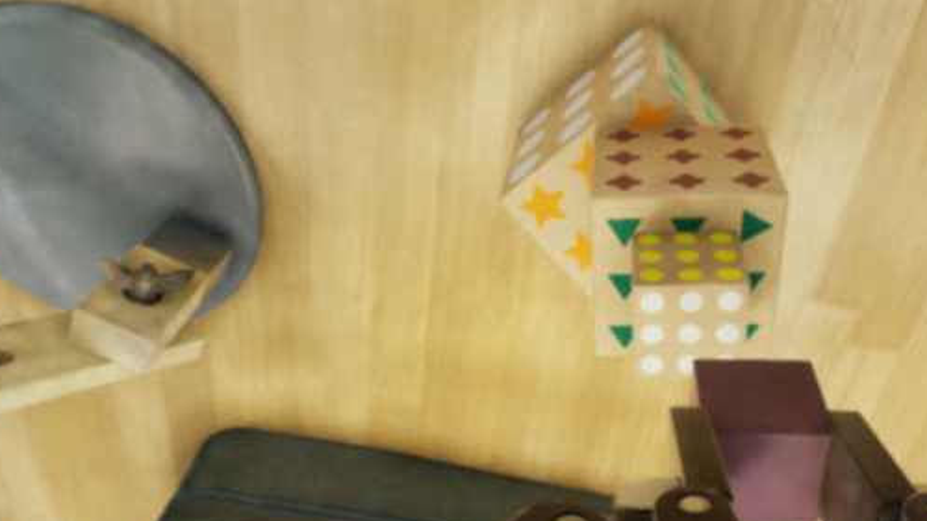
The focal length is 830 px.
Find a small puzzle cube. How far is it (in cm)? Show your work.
Position in the image: (675, 277)
Opposite edges: (632, 305), (749, 303)
Span in the image = √((749 − 632)² + (305 − 303)²) = 117 px
True span ≈ 2.9 cm
Distance = focal length × true span / span in the image = 830 × 2.9 / 117 = 20.6 cm
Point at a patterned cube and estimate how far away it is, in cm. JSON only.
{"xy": [638, 73], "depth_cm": 27.3}
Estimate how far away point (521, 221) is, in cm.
29.2
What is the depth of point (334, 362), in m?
0.421
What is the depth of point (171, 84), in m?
0.333
